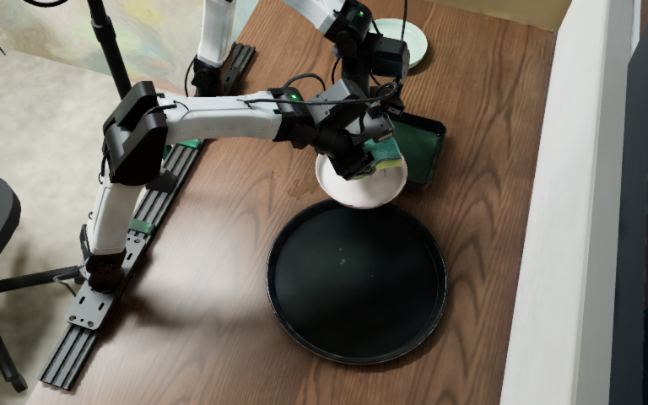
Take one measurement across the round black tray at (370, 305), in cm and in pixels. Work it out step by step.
Real size ≈ 36.1 cm
Opposite edges: (265, 275), (447, 289)
Size in the image = √((447 - 265)² + (289 - 275)²) = 183 px
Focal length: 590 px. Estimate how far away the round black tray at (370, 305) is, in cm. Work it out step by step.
Distance from the camera = focal length · real size / size in the image = 590 · 36.1 / 183 = 116.4 cm
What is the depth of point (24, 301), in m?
1.922
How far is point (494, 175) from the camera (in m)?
1.333
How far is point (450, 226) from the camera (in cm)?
125.9
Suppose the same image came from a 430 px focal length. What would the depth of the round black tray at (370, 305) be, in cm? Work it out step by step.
Distance from the camera = focal length · real size / size in the image = 430 · 36.1 / 183 = 84.8 cm
